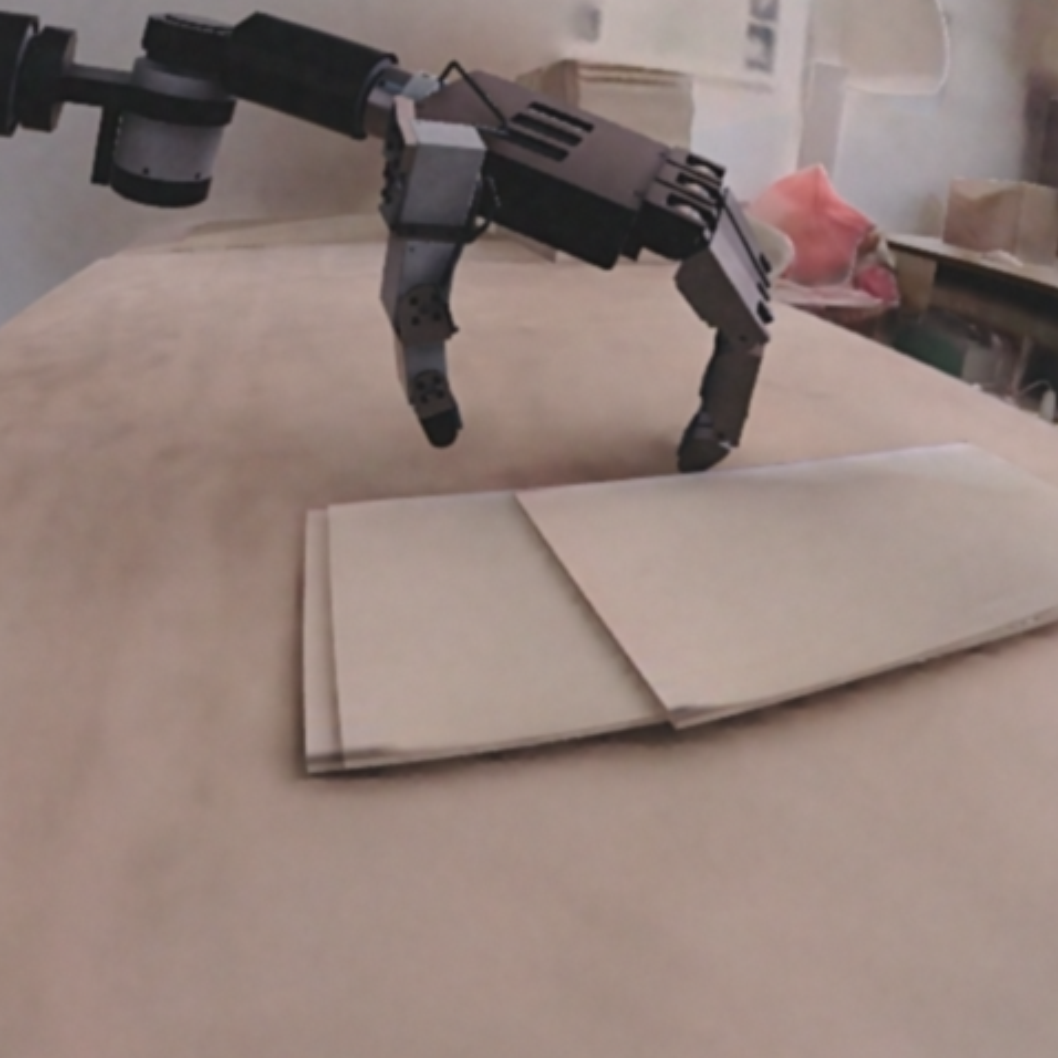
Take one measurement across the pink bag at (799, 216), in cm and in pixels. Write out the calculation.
Physical span: about 30.8 cm
Edge pixels: (770, 185), (852, 273)
Apparent span = sqrt((852 - 770)^2 + (273 - 185)^2) = 120 px
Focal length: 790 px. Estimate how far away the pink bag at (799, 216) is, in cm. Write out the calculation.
Depth = focal length * physical span / apparent span = 790 * 30.8 / 120 = 202.8 cm
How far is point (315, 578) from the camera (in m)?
0.299
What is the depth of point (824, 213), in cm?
184.9
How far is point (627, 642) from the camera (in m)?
0.268
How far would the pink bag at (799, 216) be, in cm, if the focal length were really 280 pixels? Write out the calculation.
Depth = focal length * physical span / apparent span = 280 * 30.8 / 120 = 71.9 cm
